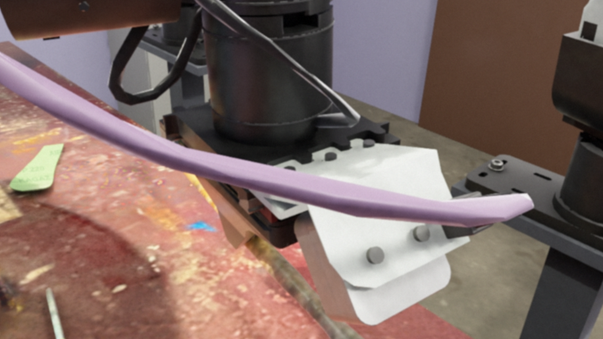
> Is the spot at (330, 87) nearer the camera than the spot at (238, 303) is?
Yep
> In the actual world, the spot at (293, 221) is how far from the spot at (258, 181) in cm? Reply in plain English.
The distance is about 10.9 cm.
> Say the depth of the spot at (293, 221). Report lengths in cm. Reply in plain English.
Somewhere near 20.7 cm.
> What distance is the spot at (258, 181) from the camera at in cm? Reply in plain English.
Looks like 9.9 cm.
